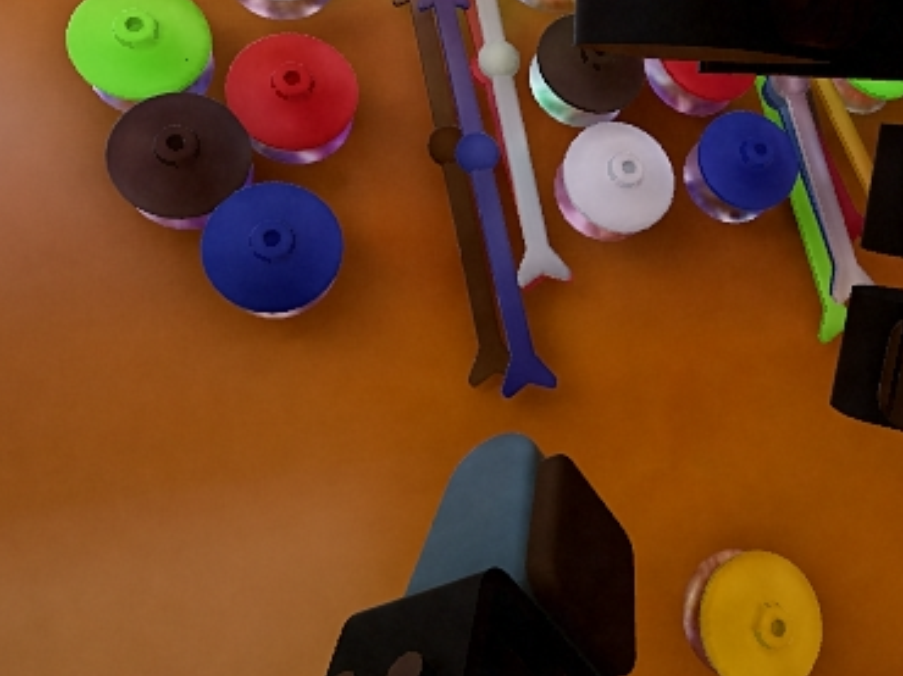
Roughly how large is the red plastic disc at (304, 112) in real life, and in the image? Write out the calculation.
Real size: about 2.5 cm
Edges: (261, 39), (329, 153)
Size in the image = sqrt((329 - 261)^2 + (153 - 39)^2) = 133 px
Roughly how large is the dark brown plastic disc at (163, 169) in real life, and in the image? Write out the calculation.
Real size: about 2.4 cm
Edges: (127, 202), (230, 110)
Size in the image = sqrt((230 - 127)^2 + (202 - 110)^2) = 138 px
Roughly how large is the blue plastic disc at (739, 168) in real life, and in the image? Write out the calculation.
Real size: about 2.5 cm
Edges: (700, 208), (780, 128)
Size in the image = sqrt((780 - 700)^2 + (208 - 128)^2) = 113 px
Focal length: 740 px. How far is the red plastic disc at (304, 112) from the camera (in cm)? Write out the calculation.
Distance = focal length * real size / size in the image = 740 * 2.5 / 133 = 13.9 cm
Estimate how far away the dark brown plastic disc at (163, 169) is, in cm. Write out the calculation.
Distance = focal length * real size / size in the image = 740 * 2.4 / 138 = 12.9 cm
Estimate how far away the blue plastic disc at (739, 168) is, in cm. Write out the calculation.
Distance = focal length * real size / size in the image = 740 * 2.5 / 113 = 16.4 cm
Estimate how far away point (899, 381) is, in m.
0.109
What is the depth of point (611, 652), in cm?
7.7
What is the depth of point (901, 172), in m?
0.110
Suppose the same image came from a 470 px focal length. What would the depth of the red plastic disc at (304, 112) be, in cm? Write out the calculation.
Distance = focal length * real size / size in the image = 470 * 2.5 / 133 = 8.8 cm
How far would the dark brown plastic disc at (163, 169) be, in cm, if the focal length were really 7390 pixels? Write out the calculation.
Distance = focal length * real size / size in the image = 7390 * 2.4 / 138 = 128.5 cm
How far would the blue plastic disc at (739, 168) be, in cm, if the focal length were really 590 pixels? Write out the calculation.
Distance = focal length * real size / size in the image = 590 * 2.5 / 113 = 13.1 cm
